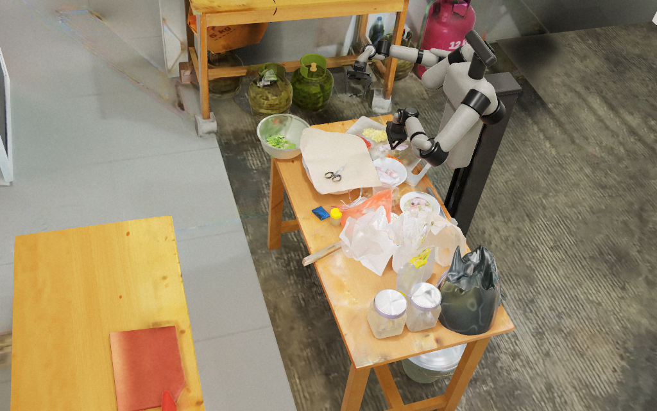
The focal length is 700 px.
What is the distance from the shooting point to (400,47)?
3000 mm

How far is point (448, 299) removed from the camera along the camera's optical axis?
2.390 meters

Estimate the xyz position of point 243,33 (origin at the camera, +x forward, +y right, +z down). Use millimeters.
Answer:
(4032, -493, -999)

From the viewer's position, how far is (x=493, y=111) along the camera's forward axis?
8.072 feet

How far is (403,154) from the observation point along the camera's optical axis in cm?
301.2

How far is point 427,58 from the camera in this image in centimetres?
299.4

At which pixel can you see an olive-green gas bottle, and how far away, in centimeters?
(265, 94), 409.0 centimeters

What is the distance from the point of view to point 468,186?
2.988 meters

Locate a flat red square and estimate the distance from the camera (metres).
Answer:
(133, 368), 2.352 metres

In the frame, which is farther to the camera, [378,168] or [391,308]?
[378,168]

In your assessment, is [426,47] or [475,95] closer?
[475,95]

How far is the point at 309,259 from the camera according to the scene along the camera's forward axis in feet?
8.396

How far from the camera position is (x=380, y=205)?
2630 mm

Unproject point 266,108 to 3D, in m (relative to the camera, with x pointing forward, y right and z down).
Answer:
(4.136, -0.368, -0.574)

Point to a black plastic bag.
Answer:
(460, 290)

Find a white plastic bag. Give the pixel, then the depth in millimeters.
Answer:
(364, 237), 2551 millimeters

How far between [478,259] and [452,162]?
50.7 cm

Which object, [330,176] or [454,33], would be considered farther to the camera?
[454,33]

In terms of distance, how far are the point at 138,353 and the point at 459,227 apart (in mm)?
1548

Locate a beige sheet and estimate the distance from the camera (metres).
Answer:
(357, 173), 2.766 metres

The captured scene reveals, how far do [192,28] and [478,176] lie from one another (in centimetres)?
192.0

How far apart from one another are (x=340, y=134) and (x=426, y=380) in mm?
1144
